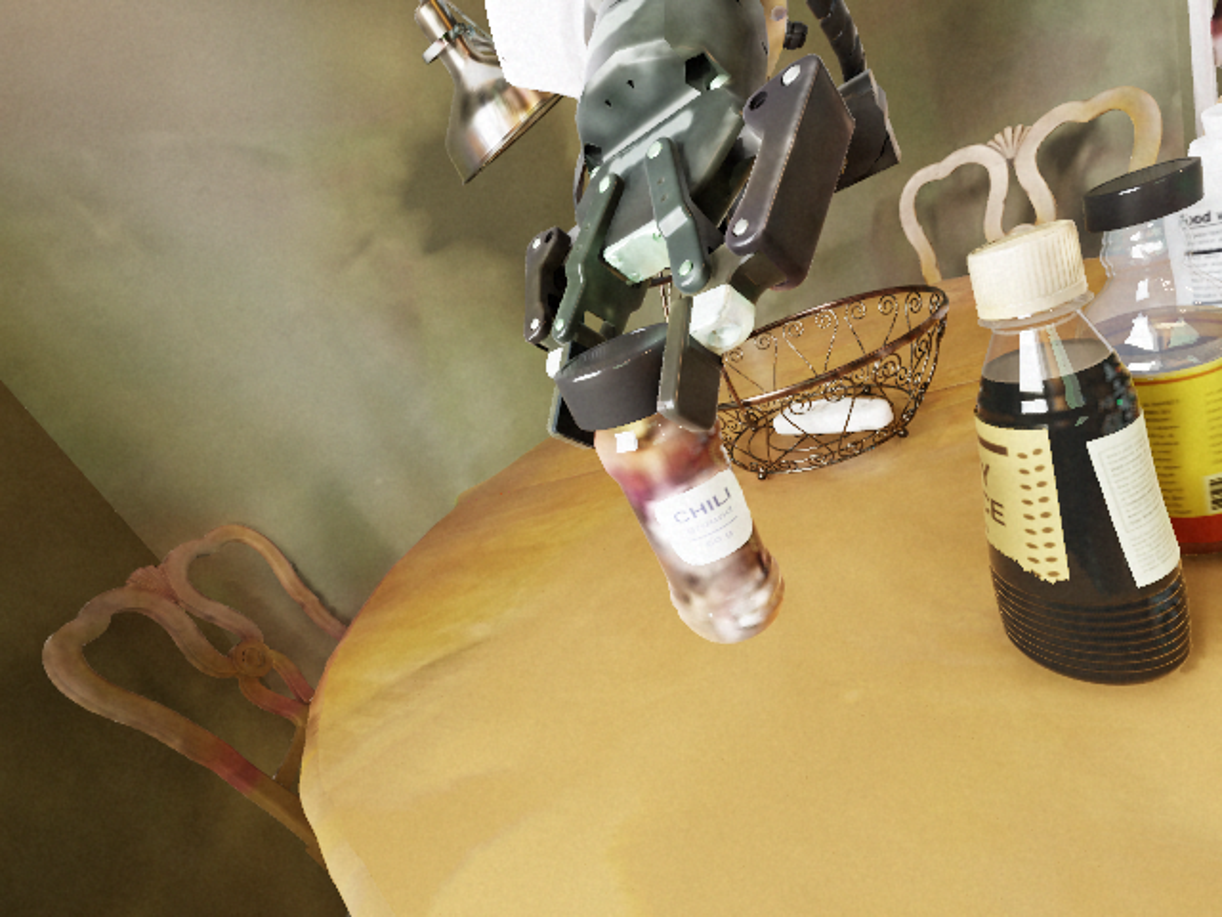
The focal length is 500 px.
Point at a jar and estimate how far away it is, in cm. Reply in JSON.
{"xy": [699, 530], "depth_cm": 17.5}
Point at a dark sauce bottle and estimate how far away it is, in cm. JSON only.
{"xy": [1085, 478], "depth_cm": 20.5}
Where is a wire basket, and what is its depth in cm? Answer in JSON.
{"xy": [862, 362], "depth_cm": 42.6}
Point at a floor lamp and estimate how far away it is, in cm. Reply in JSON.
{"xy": [482, 130], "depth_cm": 65.3}
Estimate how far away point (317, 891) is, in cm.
106.3
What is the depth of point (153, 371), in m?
1.044
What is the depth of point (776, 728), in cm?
29.6
